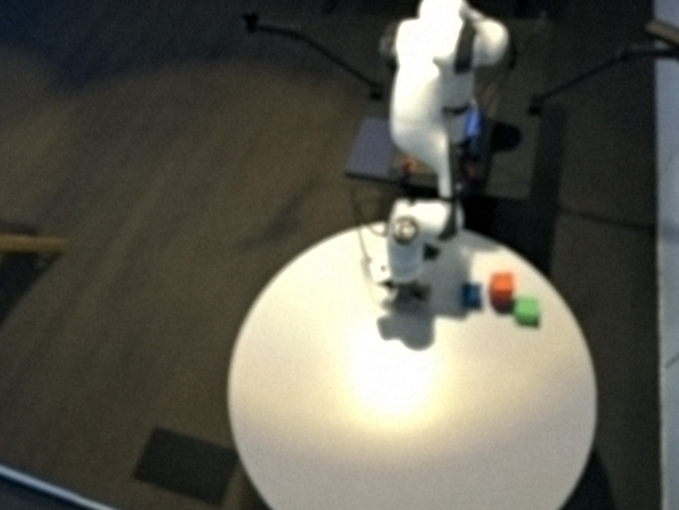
Which one is more in the foreground, point 321,432 or point 627,371? Reply in plain English.
Point 321,432 is in front.
Give the depth of point 630,322 relative to the camera. No need to be exact. Reply in plain English.
I'd say 2.1m.
Estimate depth: point 633,281. No need to be exact. Reply in plain English.
Roughly 2.2m.
What depth would a depth sensor at the camera report for point 336,459? No need to be exact. Reply in plain English.
I'd say 1.2m.
How far back from the lens is point 302,261? No need to be exact. Reply in plain English.
1.6m or so.
Depth of point 548,414 from the viewer? No need to be exact. Reply in plain English.
1.2m or so.
